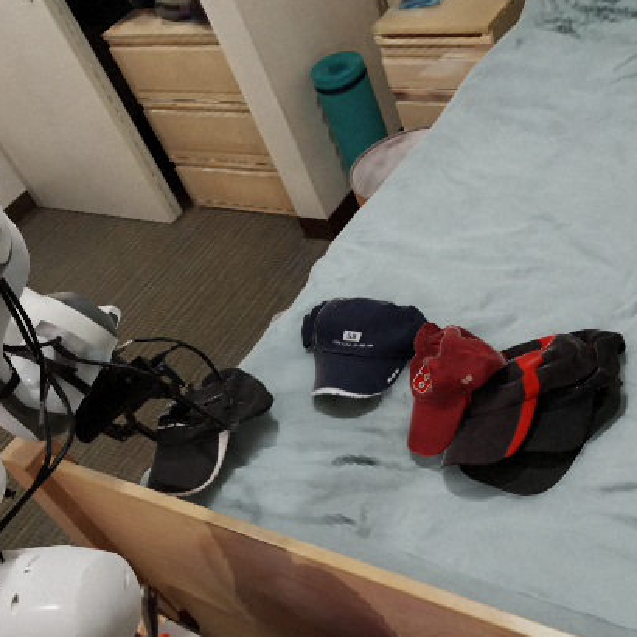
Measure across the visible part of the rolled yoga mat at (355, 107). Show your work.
Real size ≈ 17.0 cm
Endpoints: (328, 118), (377, 99)
Apparent size = sqrt((377 - 328)^2 + (118 - 99)^2) = 53 px
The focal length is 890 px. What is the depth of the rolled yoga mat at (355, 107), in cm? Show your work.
Depth = focal length * real size / apparent size = 890 * 17.0 / 53 = 285.5 cm
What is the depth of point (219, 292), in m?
3.128
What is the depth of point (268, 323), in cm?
293.4
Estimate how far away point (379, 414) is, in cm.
138.5
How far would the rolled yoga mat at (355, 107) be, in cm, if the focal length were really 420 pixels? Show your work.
Depth = focal length * real size / apparent size = 420 * 17.0 / 53 = 134.7 cm
